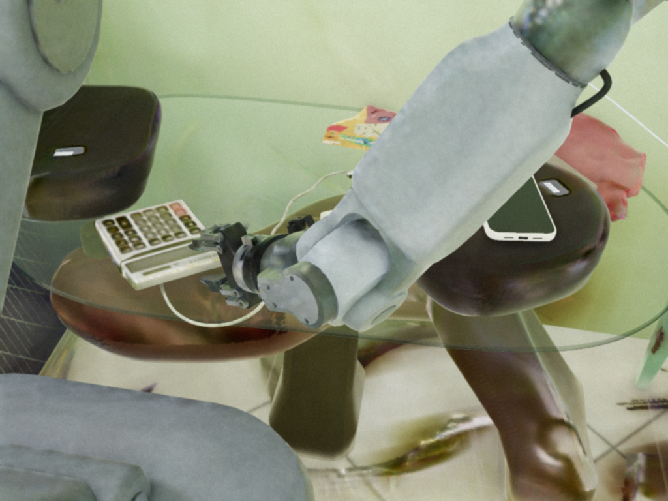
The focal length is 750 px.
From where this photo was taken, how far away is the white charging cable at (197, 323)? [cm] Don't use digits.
eighty-five centimetres
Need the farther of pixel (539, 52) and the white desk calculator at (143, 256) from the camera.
the white desk calculator at (143, 256)
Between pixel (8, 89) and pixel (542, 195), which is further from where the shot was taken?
pixel (542, 195)
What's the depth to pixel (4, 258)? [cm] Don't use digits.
fifty centimetres
